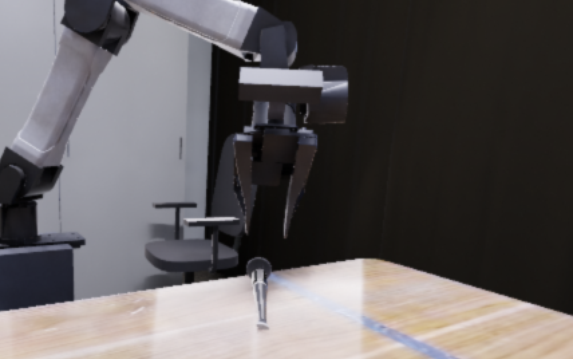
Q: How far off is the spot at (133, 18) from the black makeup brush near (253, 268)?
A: The distance is about 41 cm.
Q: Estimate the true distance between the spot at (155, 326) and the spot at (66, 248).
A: It's about 33 cm.
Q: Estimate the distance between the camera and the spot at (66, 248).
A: It's 59 cm away.
